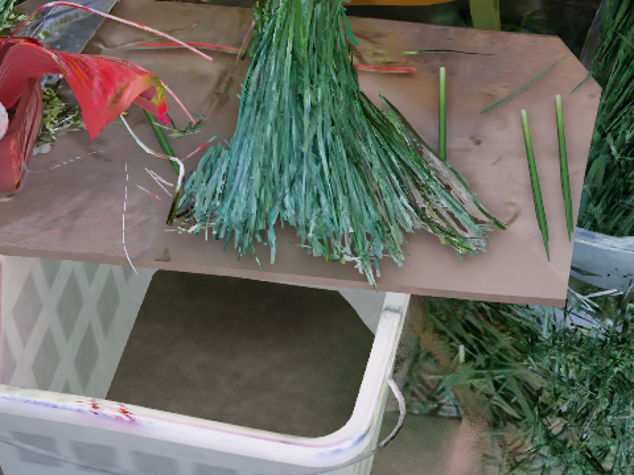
The distance from the camera to the green stalk near 443,71 is 2.69 m.
A straight line from the spot at 440,214 to the green stalk near 443,71 would be 0.24 m long.
Along the camera's viewing axis, the spot at 188,228 is 2.49 m out.
